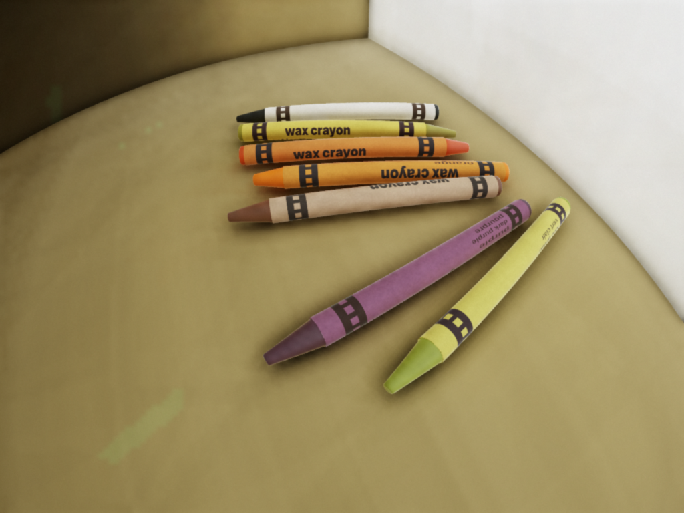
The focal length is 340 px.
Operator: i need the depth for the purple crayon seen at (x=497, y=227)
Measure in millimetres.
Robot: 93 mm
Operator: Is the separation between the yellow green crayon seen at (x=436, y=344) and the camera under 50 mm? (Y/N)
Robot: N
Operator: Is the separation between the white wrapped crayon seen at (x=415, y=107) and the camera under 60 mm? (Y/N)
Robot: N
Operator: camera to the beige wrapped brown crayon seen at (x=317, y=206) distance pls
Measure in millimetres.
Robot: 100 mm
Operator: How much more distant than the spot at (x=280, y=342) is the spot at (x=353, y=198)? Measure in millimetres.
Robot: 27 mm
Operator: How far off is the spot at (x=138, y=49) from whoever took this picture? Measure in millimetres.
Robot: 175 mm
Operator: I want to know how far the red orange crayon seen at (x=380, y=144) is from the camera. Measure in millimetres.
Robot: 120 mm
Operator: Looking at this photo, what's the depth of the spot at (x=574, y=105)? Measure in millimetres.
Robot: 102 mm
